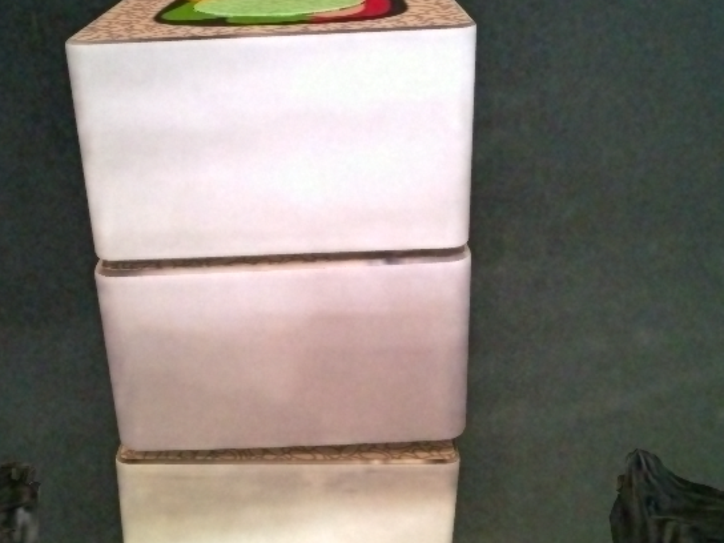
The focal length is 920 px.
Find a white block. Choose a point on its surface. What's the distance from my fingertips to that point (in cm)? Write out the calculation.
Where the fingertips would meet: at (334, 485), depth ≈ 9.8 cm
White block: at (193, 163), depth ≈ 8.5 cm
Forward = object depth - fingertip depth = 8.5 - 9.8 = -1.3 cm
Right of the fingertips ≈ -1.4 cm
Down from the fingertips ≈ -3.3 cm
Straight-line distance = √(forward² + right² + down²) = √((-1.3)² + (-1.4)² + (-3.3)²) = 3.8 cm
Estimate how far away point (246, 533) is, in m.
0.103
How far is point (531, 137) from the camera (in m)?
0.123
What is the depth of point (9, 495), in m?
0.089
